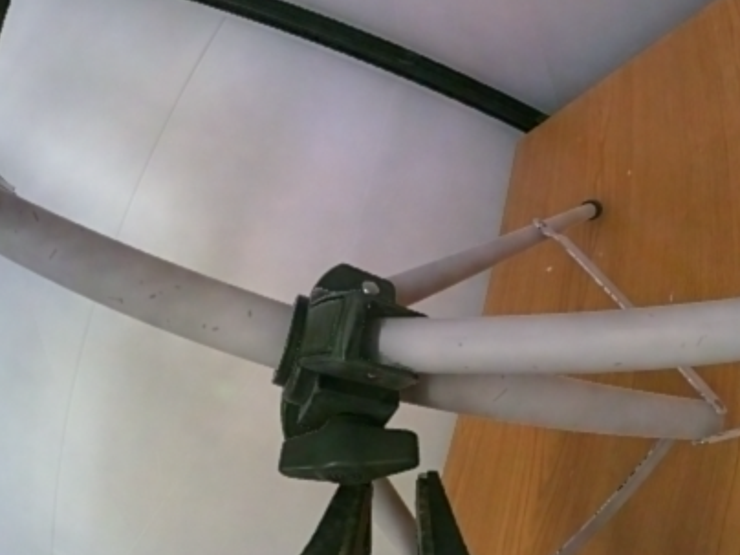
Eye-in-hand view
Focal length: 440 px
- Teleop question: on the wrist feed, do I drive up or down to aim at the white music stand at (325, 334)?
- Up
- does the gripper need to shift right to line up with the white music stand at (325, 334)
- Nope
